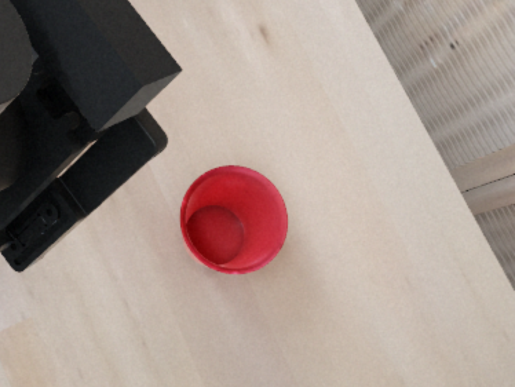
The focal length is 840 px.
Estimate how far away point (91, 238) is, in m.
0.66
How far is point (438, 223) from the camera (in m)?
0.69
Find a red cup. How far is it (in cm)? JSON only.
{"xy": [230, 212], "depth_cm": 67.2}
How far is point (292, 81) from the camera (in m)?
0.71
